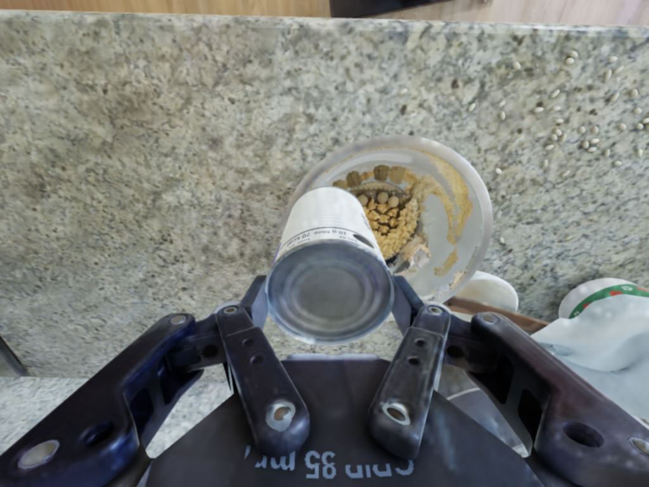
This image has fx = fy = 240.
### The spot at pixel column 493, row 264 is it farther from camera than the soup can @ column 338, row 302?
yes

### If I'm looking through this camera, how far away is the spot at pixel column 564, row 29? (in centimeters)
26 cm

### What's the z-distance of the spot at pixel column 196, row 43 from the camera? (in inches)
11 in

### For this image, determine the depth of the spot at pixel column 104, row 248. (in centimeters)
39 cm

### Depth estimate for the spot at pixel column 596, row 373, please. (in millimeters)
377 mm

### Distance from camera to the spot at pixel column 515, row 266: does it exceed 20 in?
no

